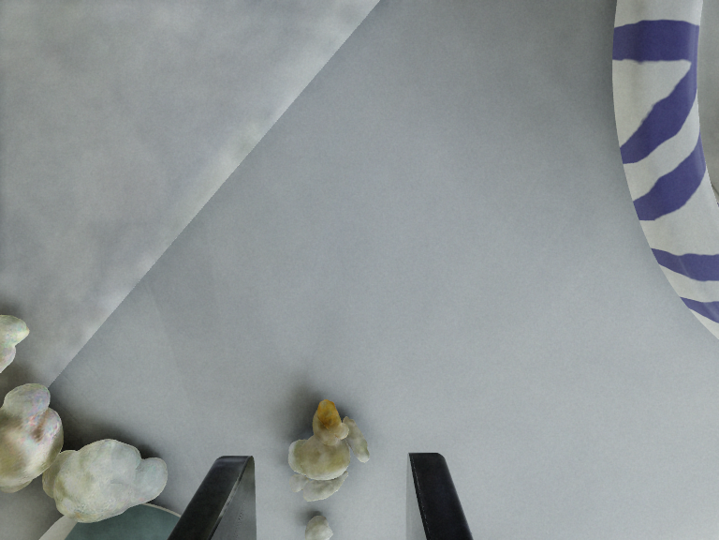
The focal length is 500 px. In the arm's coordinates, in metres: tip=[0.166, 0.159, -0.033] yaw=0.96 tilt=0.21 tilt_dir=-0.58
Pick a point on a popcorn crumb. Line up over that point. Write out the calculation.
Popcorn crumb: at (314, 532)
Where the gripper would land: (337, 388)
Offset right in the image ≈ -0.007 m
Offset up in the image ≈ -0.045 m
Image right, in the arm's axes = (cos(yaw), sin(yaw)) = (cos(0.96), sin(0.96)) = (0.574, 0.819)
Image up, in the arm's axes = (-sin(yaw), cos(yaw)) = (-0.819, 0.574)
Move = offset right × image right + offset up × image up = -0.007 × (0.574, 0.819) + (-0.045) × (-0.819, 0.574) = (0.033, -0.032) m
New position = tip + move = (0.166, 0.159) + (0.033, -0.032) = (0.199, 0.127) m
Length of the move = √(0.033² + (-0.032)²) = 0.046 m
Lined up already (within 0.02 m)? 0.046 ≥ 0.02, so no
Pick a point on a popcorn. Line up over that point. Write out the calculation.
Popcorn: at (115, 466)
Where the gripper would land: (337, 388)
Offset right in the image ≈ -0.057 m
Offset up in the image ≈ -0.017 m
Image right, in the arm's axes = (cos(yaw), sin(yaw)) = (cos(0.96), sin(0.96)) = (0.574, 0.819)
Image up, in the arm's axes = (-sin(yaw), cos(yaw)) = (-0.819, 0.574)
Move = offset right × image right + offset up × image up = -0.057 × (0.574, 0.819) + (-0.017) × (-0.819, 0.574) = (-0.019, -0.056) m
New position = tip + move = (0.166, 0.159) + (-0.019, -0.056) = (0.147, 0.103) m
Length of the move = √((-0.019)² + (-0.056)²) = 0.059 m
Lined up already (within 0.02 m)? 0.059 ≥ 0.02, so no
